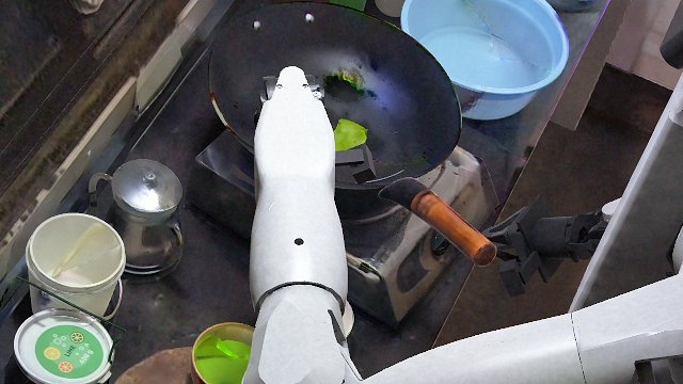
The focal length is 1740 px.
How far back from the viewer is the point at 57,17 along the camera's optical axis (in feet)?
8.544

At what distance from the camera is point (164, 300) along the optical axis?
2426 mm

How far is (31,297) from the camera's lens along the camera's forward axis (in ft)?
7.662

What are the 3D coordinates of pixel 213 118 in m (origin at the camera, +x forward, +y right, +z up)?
(2.681, -0.197, 0.113)

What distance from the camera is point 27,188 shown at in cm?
236.7

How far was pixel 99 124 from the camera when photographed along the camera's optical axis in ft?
8.099

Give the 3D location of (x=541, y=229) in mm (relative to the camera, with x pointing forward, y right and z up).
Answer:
(2358, 272, -51)

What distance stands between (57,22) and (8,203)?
370 millimetres

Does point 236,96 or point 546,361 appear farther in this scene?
point 236,96

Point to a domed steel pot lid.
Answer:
(157, 198)

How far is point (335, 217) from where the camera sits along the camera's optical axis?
6.219 feet

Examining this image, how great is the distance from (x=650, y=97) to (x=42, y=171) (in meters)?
1.888

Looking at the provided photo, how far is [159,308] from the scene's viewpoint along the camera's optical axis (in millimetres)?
2414

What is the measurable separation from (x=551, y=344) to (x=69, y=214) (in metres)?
0.891

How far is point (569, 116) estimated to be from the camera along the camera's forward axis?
3.905 m

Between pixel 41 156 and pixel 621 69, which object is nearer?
pixel 41 156

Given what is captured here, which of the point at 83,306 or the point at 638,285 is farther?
the point at 83,306

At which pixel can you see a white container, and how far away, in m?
[63,239], 2.352 m

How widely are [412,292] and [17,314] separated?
550 millimetres
